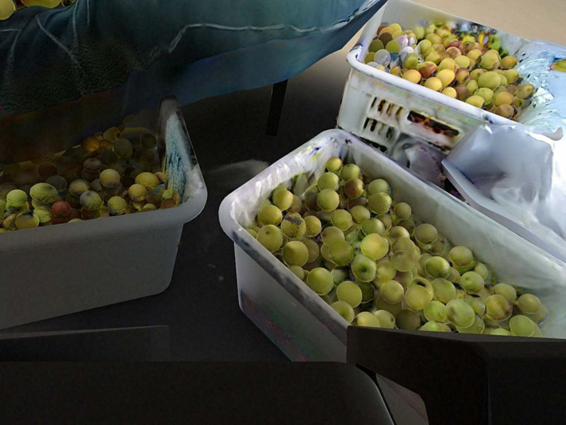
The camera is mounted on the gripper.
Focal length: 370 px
Next, the distance between the crate at (91, 262) and the spot at pixel (134, 366). Report lengths in mm. 490 mm
How far is the spot at pixel (406, 362) from me, looking through this camera? Report lengths in mm. 68 mm
In terms of distance from the camera, by what margin does the spot at pixel (473, 74) exceed the spot at pixel (560, 155)? Report lengths in mm. 179 mm
What depth does the camera see the crate at (91, 262) at? Report lengths in mm. 473 mm
I'm trying to figure out if the spot at pixel (134, 366) or the spot at pixel (497, 229) is closer to the camera. Which? The spot at pixel (134, 366)
Estimate the distance that separates the spot at pixel (406, 362) and the spot at pixel (560, 155). Report lengths in mm. 657 mm
depth of the spot at pixel (55, 163)
Report lengths in mm. 580 mm
Work out how far the spot at pixel (127, 268) is from the camera's viewpoint. Report lengths in mm. 513 mm
